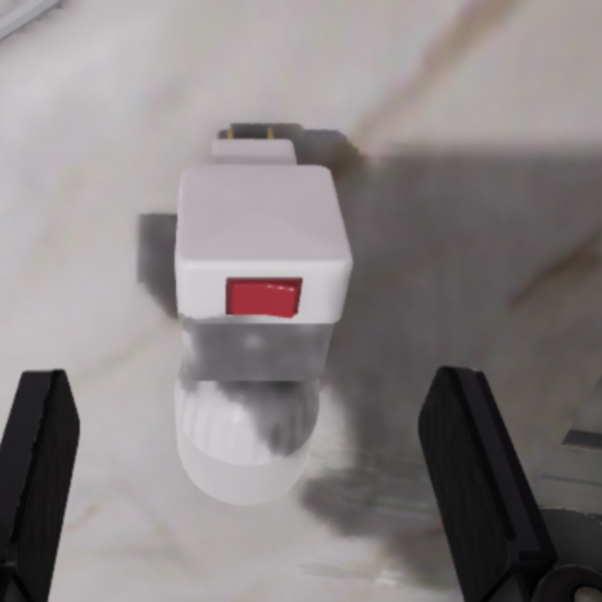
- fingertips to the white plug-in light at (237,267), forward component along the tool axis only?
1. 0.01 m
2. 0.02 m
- 2
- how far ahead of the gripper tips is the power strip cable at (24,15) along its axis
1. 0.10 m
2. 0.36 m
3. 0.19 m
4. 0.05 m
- 1
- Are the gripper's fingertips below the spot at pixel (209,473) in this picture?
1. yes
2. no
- 2
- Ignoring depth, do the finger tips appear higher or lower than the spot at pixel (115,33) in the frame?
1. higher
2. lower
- 2
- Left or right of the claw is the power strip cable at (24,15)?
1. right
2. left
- 2
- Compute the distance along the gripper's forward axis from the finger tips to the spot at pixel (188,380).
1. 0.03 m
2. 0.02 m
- 1
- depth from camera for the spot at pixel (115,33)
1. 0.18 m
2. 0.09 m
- 1
